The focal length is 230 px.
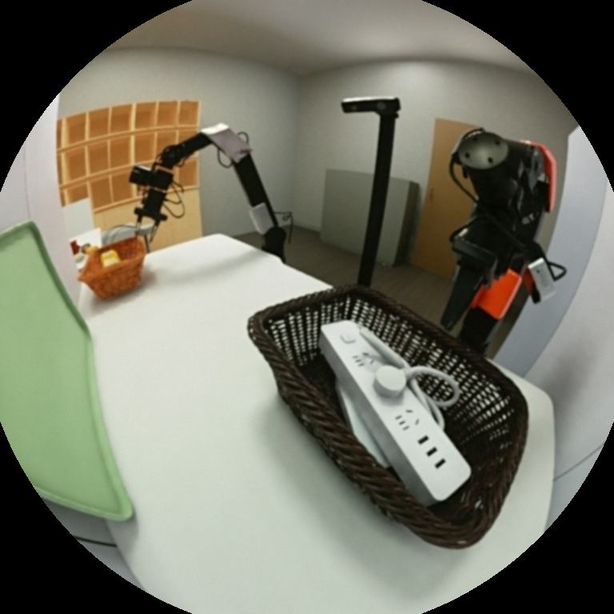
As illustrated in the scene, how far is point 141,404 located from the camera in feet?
0.753

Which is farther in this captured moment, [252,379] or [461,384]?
[252,379]

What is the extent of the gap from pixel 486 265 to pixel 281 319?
0.234 meters

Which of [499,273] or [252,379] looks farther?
[252,379]

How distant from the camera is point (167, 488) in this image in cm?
15.1

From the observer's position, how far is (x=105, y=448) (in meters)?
0.157

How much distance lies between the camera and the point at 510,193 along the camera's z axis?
0.484 feet

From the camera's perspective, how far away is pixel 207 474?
0.578 feet

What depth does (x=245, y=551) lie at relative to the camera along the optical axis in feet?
0.370

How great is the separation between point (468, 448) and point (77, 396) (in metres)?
0.487

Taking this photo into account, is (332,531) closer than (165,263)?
Yes

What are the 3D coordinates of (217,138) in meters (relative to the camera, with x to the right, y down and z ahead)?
(-0.238, -0.448, 0.452)

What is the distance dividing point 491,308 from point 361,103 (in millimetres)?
466

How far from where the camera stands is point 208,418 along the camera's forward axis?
23.5cm

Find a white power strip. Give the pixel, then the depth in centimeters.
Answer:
(410,458), 14.1 centimeters

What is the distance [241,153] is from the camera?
0.508m

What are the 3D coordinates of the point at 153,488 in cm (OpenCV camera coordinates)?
(-16.4, 19.4, 14.4)

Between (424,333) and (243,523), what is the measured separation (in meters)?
0.298
